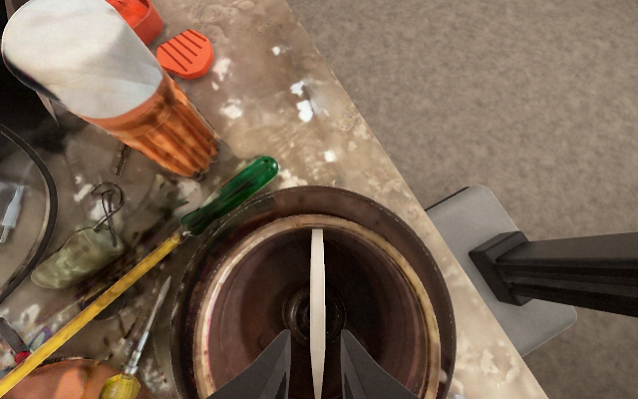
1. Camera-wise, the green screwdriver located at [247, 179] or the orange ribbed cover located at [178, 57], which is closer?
The green screwdriver
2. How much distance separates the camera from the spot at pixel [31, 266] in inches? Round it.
~9 inches
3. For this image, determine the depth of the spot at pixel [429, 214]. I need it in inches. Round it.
~32 inches
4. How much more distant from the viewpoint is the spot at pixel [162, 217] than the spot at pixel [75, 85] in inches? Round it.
~5 inches
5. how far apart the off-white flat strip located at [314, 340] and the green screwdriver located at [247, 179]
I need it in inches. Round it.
~5 inches
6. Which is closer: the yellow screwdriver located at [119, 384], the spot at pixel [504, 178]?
The yellow screwdriver located at [119, 384]
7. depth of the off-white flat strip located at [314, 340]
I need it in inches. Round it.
~7 inches
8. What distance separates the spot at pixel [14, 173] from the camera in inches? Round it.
~10 inches
